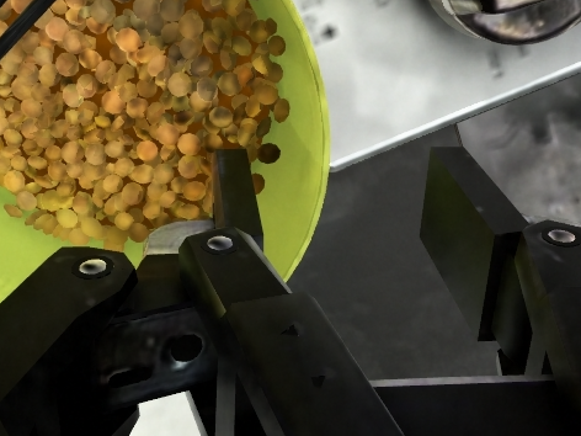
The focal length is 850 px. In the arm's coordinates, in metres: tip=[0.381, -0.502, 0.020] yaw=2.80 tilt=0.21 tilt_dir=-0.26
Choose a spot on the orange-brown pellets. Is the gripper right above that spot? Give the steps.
Orange-brown pellets: at (243, 91)
Where the gripper would land: (344, 72)
Error right in the image ≈ -0.025 m
Error up in the image ≈ 0.003 m
Image right, in the arm's axes = (cos(yaw), sin(yaw)) = (cos(2.80), sin(2.80)) = (-0.942, 0.335)
Image up, in the arm's axes = (-sin(yaw), cos(yaw)) = (-0.335, -0.942)
Move = error right × image right + error up × image up = -0.025 × (-0.942, 0.335) + 0.003 × (-0.335, -0.942) = (0.023, -0.011) m
New position = tip + move = (0.381, -0.502) + (0.023, -0.011) = (0.404, -0.513) m
Distance to move = √(0.023² + (-0.011)²) = 0.025 m
Lined up (within 0.02 m)? 0.025 ≥ 0.02, so no
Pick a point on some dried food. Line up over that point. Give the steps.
Dried food: at (92, 78)
Where the gripper would land: (344, 72)
Error right in the image ≈ -0.062 m
Error up in the image ≈ 0.007 m
Image right, in the arm's axes = (cos(yaw), sin(yaw)) = (cos(2.80), sin(2.80)) = (-0.942, 0.335)
Image up, in the arm's axes = (-sin(yaw), cos(yaw)) = (-0.335, -0.942)
Move = error right × image right + error up × image up = -0.062 × (-0.942, 0.335) + 0.007 × (-0.335, -0.942) = (0.056, -0.027) m
New position = tip + move = (0.381, -0.502) + (0.056, -0.027) = (0.437, -0.529) m
Distance to move = √(0.056² + (-0.027)²) = 0.062 m
Lined up before moving (within 0.02 m)? 0.062 ≥ 0.02, so no
